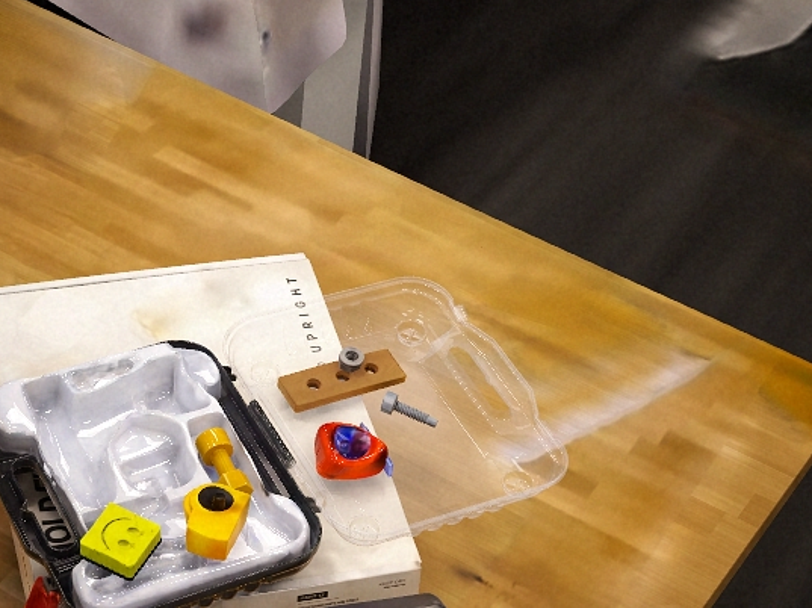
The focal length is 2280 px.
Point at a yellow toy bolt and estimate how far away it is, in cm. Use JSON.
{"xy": [215, 445], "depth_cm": 197.1}
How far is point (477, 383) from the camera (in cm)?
230.8
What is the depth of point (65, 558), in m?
1.90
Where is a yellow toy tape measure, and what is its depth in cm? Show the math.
Location: (206, 513)
Edges: (184, 511), (241, 530)
Size in the image = √((241 - 184)² + (530 - 511)²) = 60 px
Actual size ≈ 5.1 cm
Distance from the camera = focal length × actual size / size in the image = 2280 × 5.1 / 60 = 193.8 cm
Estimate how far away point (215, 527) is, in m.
1.87
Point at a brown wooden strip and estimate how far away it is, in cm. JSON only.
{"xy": [328, 380], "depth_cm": 210.2}
